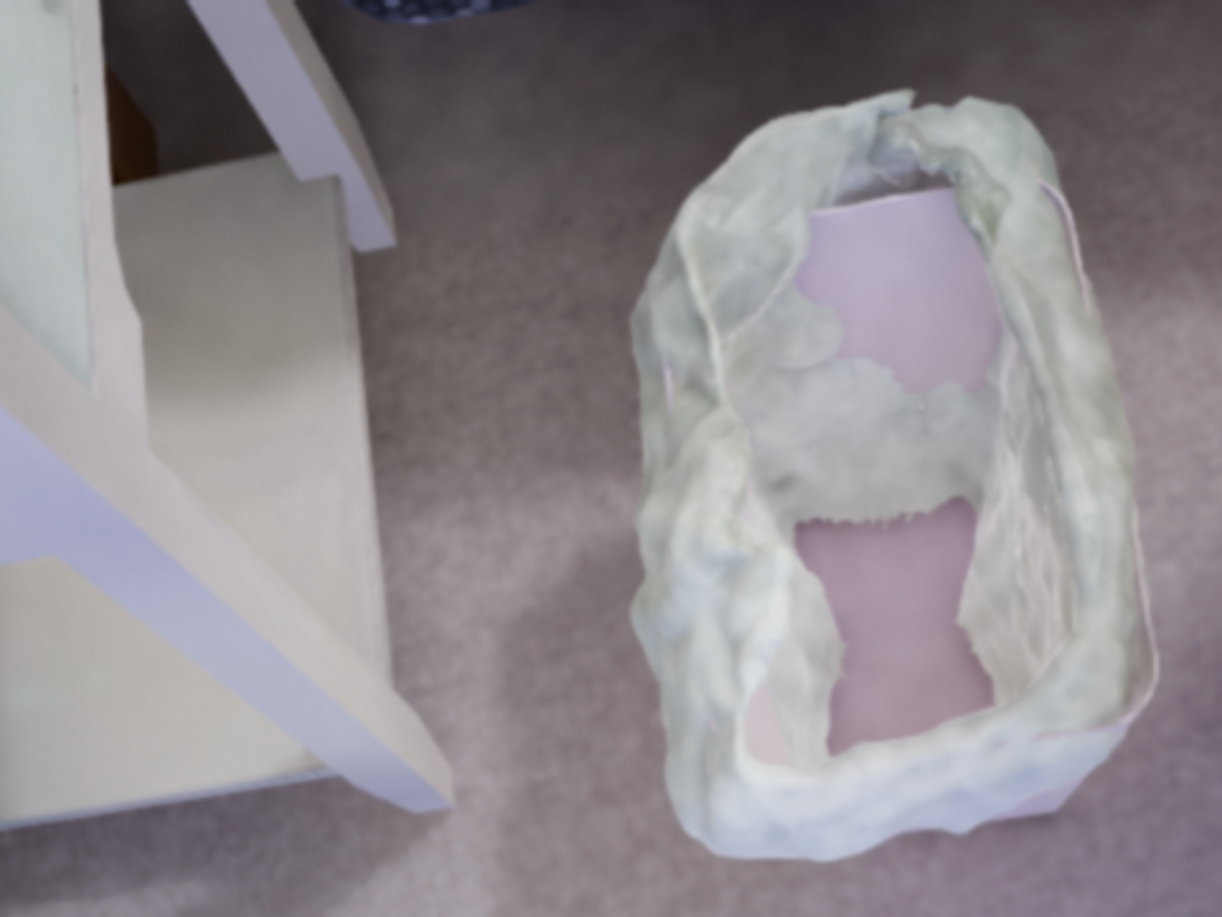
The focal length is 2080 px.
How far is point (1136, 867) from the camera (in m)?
1.020
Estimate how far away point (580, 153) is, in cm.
118.1
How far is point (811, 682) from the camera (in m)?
1.006
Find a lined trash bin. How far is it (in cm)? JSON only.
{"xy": [852, 301], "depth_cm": 90.7}
